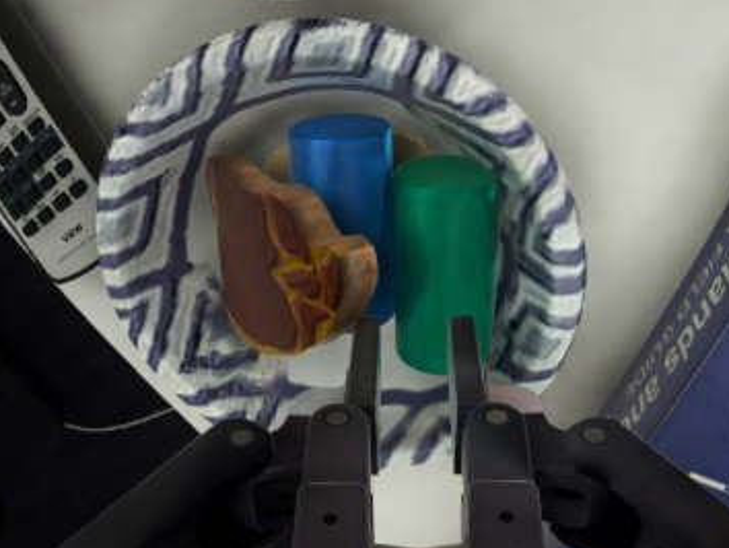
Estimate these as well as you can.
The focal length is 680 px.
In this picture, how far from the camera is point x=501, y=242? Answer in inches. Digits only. 8.1
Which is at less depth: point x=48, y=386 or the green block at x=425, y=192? green block at x=425, y=192
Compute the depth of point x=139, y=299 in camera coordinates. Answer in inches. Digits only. 8.5
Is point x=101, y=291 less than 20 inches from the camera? Yep.
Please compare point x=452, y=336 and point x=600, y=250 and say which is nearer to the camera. point x=452, y=336
